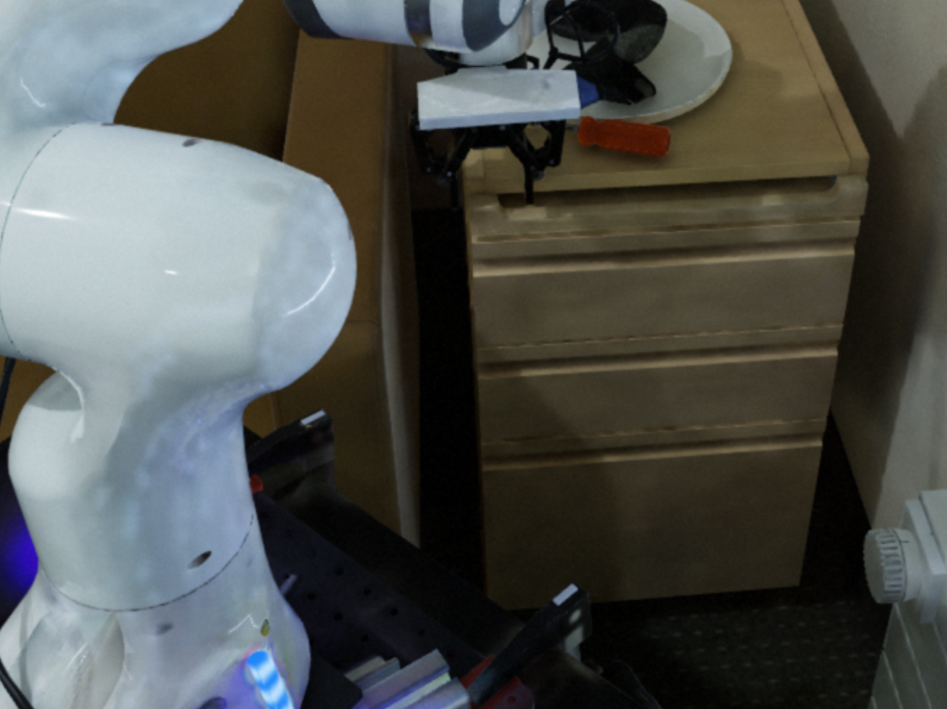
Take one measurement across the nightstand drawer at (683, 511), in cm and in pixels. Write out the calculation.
Physical span ≈ 38.2 cm
Edge pixels: (484, 525), (812, 502)
Apparent span = √((812 − 484)² + (525 − 502)²) = 329 px
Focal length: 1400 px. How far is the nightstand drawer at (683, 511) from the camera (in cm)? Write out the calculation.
Depth = focal length × physical span / apparent span = 1400 × 38.2 / 329 = 162.6 cm
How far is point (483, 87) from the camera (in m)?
1.14
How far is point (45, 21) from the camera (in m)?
0.58
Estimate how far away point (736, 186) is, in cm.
138.5
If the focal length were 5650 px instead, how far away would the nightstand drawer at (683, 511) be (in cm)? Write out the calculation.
Depth = focal length × physical span / apparent span = 5650 × 38.2 / 329 = 656.0 cm
